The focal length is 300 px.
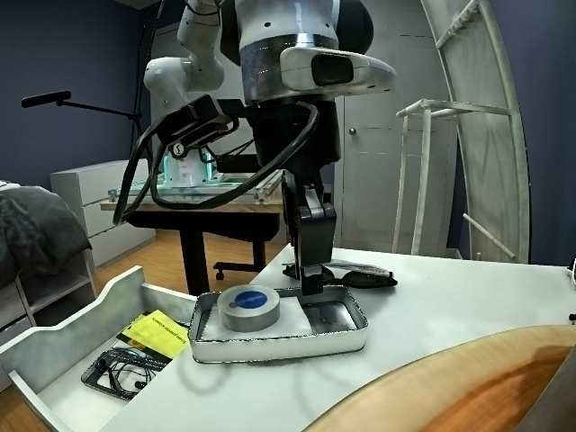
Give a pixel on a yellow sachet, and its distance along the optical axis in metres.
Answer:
(132, 335), 0.423 metres

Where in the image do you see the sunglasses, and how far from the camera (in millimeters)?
(383, 278), 345 millimeters

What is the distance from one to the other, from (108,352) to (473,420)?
494 mm

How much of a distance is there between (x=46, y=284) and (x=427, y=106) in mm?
1783

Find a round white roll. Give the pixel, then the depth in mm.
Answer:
(255,304), 243 mm

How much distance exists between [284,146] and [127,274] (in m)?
0.417

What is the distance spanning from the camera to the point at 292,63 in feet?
0.634

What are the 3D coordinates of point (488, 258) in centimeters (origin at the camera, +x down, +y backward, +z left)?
(16.3, -93.7, -76.2)

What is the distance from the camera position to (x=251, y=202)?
78.4 centimetres

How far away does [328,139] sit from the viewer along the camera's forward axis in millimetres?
230

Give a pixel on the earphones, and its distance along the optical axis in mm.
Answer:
(97, 367), 340 mm

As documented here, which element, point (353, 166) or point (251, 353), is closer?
point (251, 353)

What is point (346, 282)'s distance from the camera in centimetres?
34.5

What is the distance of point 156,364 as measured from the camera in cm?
37.7

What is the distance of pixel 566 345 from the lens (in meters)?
0.108

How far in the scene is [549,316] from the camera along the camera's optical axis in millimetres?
230

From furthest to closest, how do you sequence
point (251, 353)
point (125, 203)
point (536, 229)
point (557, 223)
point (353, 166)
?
point (353, 166)
point (536, 229)
point (557, 223)
point (251, 353)
point (125, 203)

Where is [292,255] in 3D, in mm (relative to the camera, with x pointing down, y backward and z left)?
(59, -440, -6)

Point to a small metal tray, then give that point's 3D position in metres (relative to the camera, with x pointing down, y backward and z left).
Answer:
(292, 348), at (0.107, -0.221, -0.004)

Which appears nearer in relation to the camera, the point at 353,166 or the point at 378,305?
the point at 378,305

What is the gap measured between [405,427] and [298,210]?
0.526 ft

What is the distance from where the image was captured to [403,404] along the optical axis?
105 millimetres
